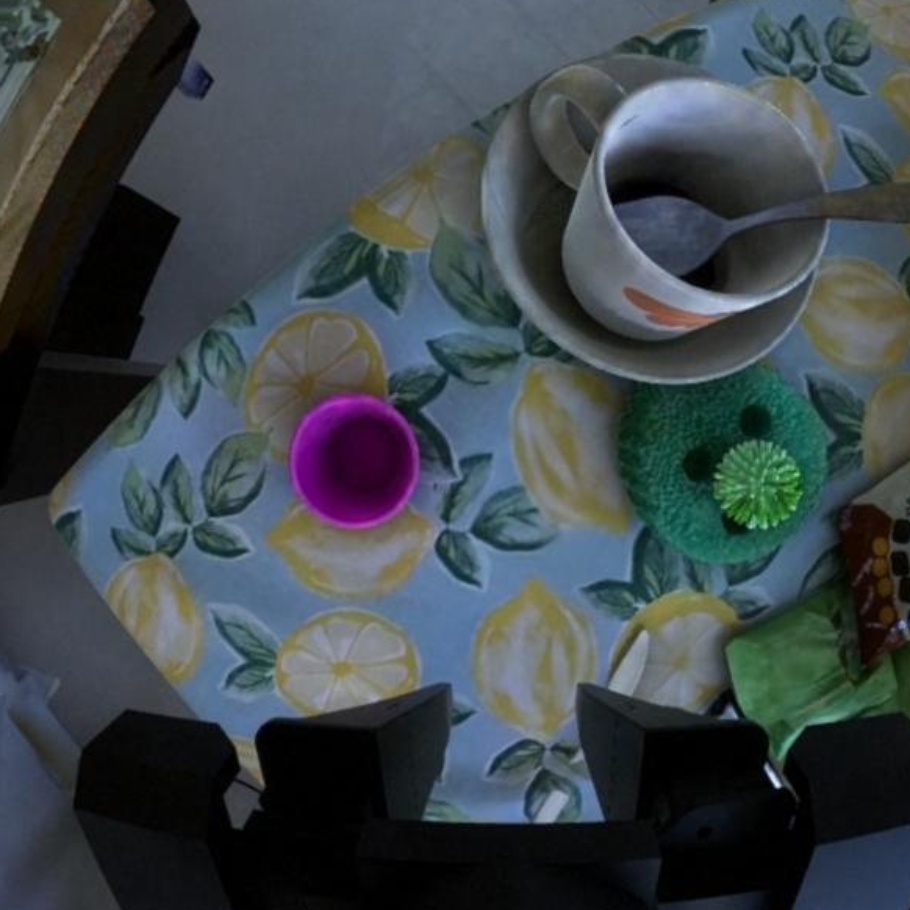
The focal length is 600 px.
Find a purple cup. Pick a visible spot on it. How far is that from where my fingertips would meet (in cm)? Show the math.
Where the fingertips would meet: pixel (514, 693), depth ≈ 18.9 cm
Purple cup: pixel (329, 447), depth ≈ 28.0 cm
Ahead = object depth − fingertip depth = 28.0 − 18.9 = 9.1 cm
Right of the fingertips ≈ -9.1 cm
Down from the fingertips ≈ -8.9 cm
Straight-line distance = √(ahead² + right² + down²) = √(9.1² + (-9.1)² + (-8.9)²) = 15.6 cm
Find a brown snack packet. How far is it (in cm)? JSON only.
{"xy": [895, 609], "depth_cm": 28.2}
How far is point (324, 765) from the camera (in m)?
0.12
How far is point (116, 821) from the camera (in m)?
0.09
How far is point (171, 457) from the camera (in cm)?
27.9
